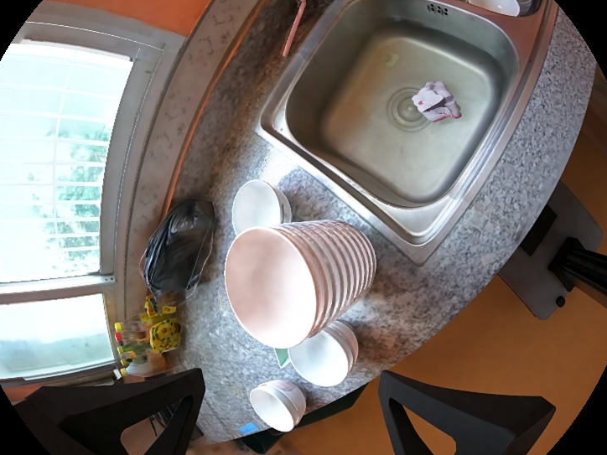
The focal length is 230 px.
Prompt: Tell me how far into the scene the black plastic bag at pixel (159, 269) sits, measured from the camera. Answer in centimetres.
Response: The black plastic bag at pixel (159, 269) lies at roughly 46.9 cm from the camera.

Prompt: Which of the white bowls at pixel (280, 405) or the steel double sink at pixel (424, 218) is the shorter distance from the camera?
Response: Comparing the white bowls at pixel (280, 405) with the steel double sink at pixel (424, 218), the nearer to the camera is the steel double sink.

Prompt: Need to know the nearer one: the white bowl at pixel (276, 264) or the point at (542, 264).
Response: In this photo, of the white bowl at pixel (276, 264) and the point at (542, 264), the one closer to the camera is the white bowl at pixel (276, 264).

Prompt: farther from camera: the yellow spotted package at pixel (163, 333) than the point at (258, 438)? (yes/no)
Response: no

